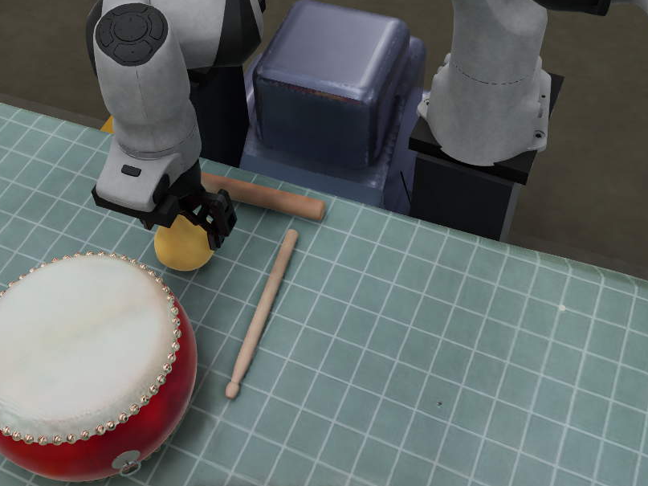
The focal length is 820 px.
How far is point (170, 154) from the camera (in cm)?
85.5
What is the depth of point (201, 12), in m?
0.85
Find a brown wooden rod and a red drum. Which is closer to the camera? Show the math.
Brown wooden rod: pixel (242, 193), depth ≈ 110.7 cm
Red drum: pixel (95, 345), depth ≈ 84.5 cm
Depths: 84.5 < 110.7
Closer: red drum
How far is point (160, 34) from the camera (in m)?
0.77
